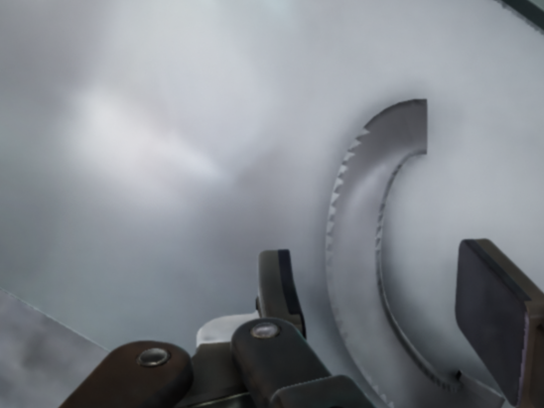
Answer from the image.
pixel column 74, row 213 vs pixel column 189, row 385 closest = pixel column 189, row 385
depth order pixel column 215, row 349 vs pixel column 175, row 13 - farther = pixel column 175, row 13
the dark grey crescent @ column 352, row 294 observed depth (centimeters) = 20
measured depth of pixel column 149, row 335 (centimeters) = 20
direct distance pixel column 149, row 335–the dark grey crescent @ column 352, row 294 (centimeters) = 6
